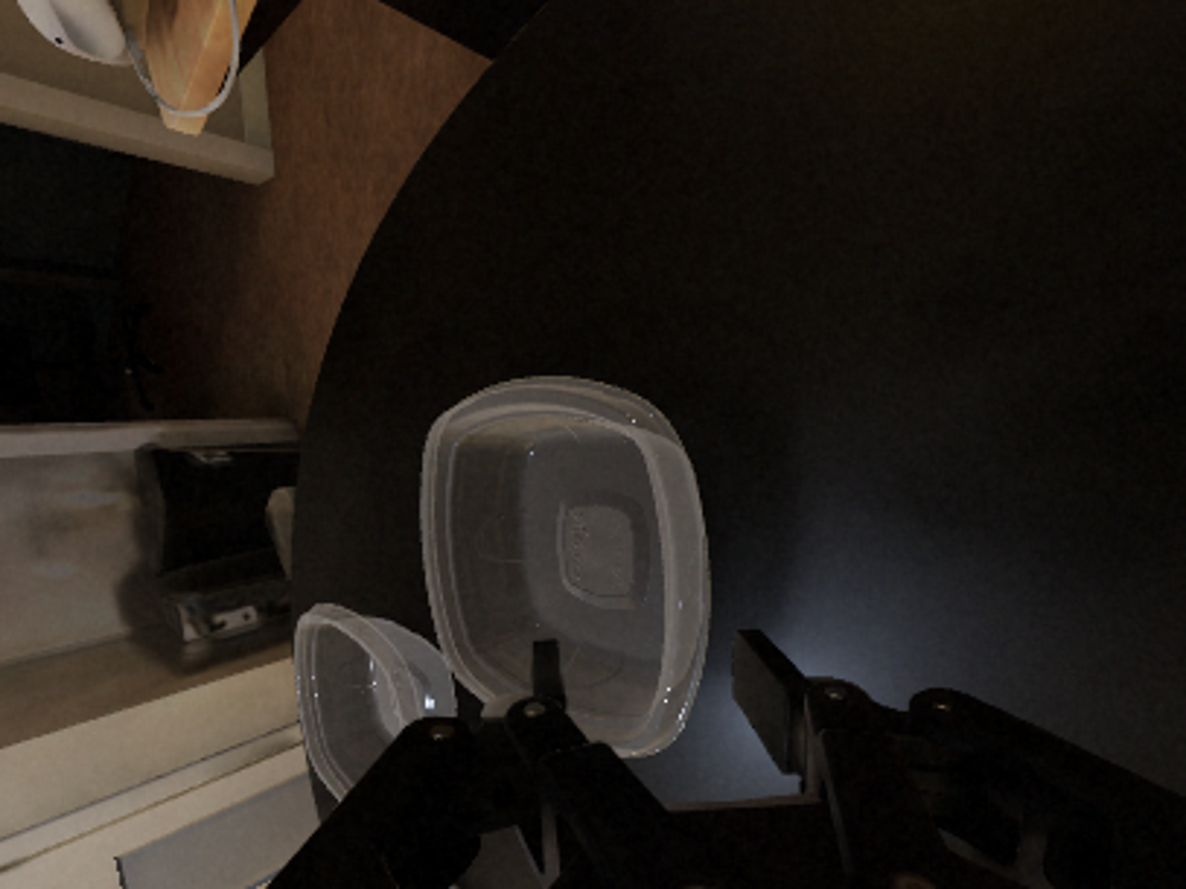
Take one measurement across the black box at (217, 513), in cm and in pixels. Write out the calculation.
True span ~ 38.6 cm
Edge pixels: (217, 448), (217, 562)
Span in pixels = 562 - 448 = 114 px
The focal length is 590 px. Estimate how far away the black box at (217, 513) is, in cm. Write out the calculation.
Depth = focal length * true span / span in pixels = 590 * 38.6 / 114 = 199.8 cm
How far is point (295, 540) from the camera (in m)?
0.601
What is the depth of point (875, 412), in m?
0.223
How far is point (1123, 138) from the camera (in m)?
0.168
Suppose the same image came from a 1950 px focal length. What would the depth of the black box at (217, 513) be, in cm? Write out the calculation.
Depth = focal length * true span / span in pixels = 1950 * 38.6 / 114 = 660.3 cm
